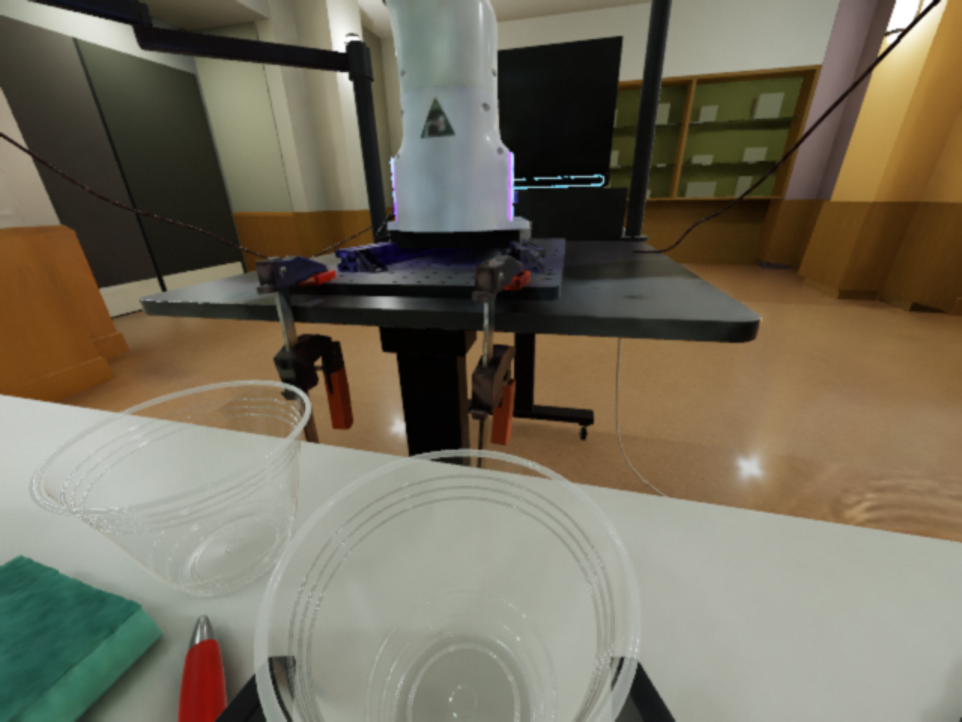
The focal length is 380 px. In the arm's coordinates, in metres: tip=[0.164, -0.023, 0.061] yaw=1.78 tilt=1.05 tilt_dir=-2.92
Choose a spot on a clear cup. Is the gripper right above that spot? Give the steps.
Clear cup: at (441, 588)
Spot straight below the gripper: (460, 716)
Gap right in the picture ~ -0.009 m
Gap up in the picture ~ 0.035 m
Picture right, in the arm's axes = (cos(yaw), sin(yaw)) = (cos(1.78), sin(1.78)) = (-0.208, 0.978)
Picture up, in the arm's axes = (-sin(yaw), cos(yaw)) = (-0.978, -0.208)
Move = gap right * picture right + gap up * picture up = -0.009 * (-0.208, 0.978) + 0.035 * (-0.978, -0.208) = (-0.032, -0.016) m
Goal = tip + move = (0.164, -0.023) + (-0.032, -0.016) = (0.132, -0.039) m
Distance to move = sqrt((-0.032)**2 + (-0.016)**2) = 0.036 m
Lined up (within 0.02 m)? 0.036 >= 0.02, so no
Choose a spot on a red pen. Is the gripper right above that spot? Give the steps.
Red pen: at (209, 698)
Spot straight below the gripper: (460, 716)
Gap right in the picture ~ -0.083 m
Gap up in the picture ~ 0.002 m
Picture right, in the arm's axes = (cos(yaw), sin(yaw)) = (cos(1.78), sin(1.78)) = (-0.208, 0.978)
Picture up, in the arm's axes = (-sin(yaw), cos(yaw)) = (-0.978, -0.208)
Move = gap right * picture right + gap up * picture up = -0.083 * (-0.208, 0.978) + 0.002 * (-0.978, -0.208) = (0.015, -0.082) m
Goal = tip + move = (0.164, -0.023) + (0.015, -0.082) = (0.179, -0.105) m
Distance to move = sqrt(0.015**2 + (-0.082)**2) = 0.083 m
Lined up (within 0.02 m)? 0.083 >= 0.02, so no
